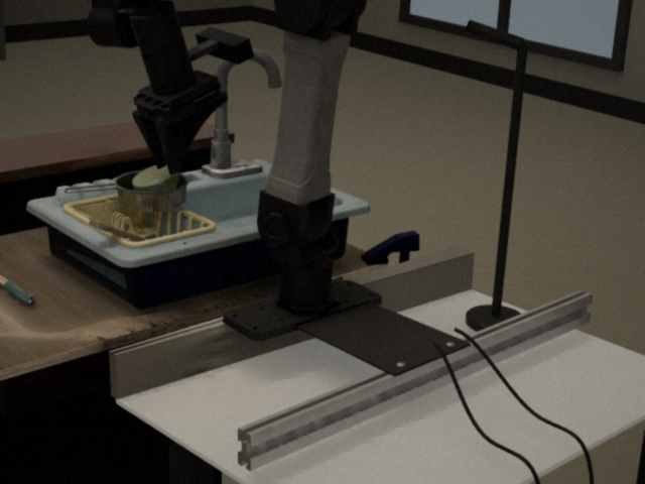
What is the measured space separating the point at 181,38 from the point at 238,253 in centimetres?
28.0

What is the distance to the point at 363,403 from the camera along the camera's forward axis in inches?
49.31

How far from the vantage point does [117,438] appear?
191.6 cm

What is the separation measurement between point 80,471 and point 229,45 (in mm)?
733

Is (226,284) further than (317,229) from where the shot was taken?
Yes

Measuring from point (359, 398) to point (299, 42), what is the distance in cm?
39.1

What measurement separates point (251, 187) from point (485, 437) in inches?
25.66

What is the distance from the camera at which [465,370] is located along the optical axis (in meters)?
1.352

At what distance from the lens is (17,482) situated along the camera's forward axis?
1.778 metres

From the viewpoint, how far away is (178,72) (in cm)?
145.5

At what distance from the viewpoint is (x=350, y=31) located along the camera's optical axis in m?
1.311

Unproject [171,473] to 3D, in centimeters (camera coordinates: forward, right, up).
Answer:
(129.0, -16.5, -25.4)

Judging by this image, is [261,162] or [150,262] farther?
[261,162]

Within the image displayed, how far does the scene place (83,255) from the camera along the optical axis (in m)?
1.523

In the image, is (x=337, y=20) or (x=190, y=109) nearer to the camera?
(x=337, y=20)

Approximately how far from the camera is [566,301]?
1471 millimetres

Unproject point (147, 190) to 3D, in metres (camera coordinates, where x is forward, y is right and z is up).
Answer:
(1.554, -0.231, 0.069)
